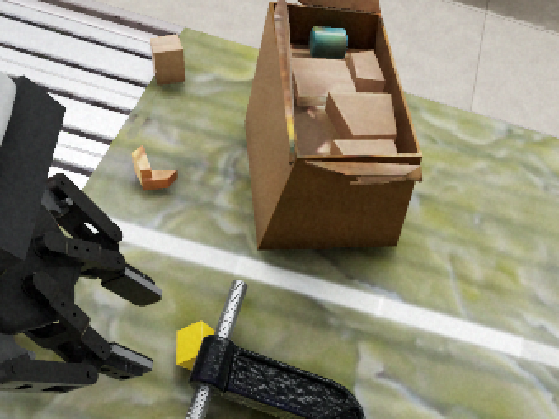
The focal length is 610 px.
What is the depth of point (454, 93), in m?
1.82
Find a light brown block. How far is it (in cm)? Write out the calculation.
Pixel: (173, 73)
Edges: (165, 36), (171, 83)
Span in pixels = sqrt((171 - 165)^2 + (83 - 36)^2) = 47 px
Physical span ≈ 4.5 cm
Depth = focal length * physical span / span in pixels = 610 * 4.5 / 47 = 58.4 cm
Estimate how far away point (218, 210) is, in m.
0.54
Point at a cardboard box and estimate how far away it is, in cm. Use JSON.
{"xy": [314, 218], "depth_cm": 48.7}
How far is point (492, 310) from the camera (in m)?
0.53
